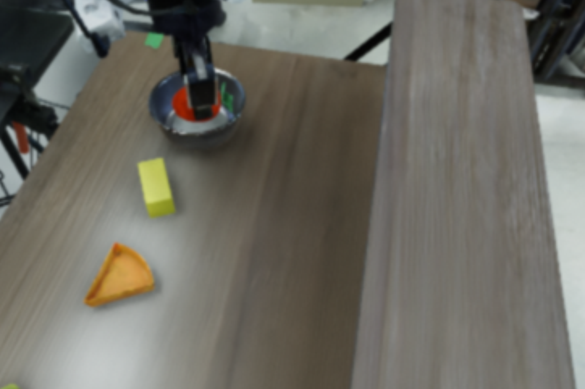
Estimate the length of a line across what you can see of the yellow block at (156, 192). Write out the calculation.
True span ≈ 6.5 cm
Opposite edges: (150, 161), (162, 216)
Span in pixels = √((162 - 150)² + (216 - 161)²) = 56 px
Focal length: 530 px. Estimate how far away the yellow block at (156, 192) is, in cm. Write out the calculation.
Depth = focal length · true span / span in pixels = 530 · 6.5 / 56 = 61.5 cm
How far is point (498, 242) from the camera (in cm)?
43.0
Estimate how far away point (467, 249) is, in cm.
42.6
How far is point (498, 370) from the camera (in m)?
0.37
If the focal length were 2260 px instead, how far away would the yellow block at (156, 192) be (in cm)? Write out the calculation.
Depth = focal length · true span / span in pixels = 2260 · 6.5 / 56 = 262.3 cm
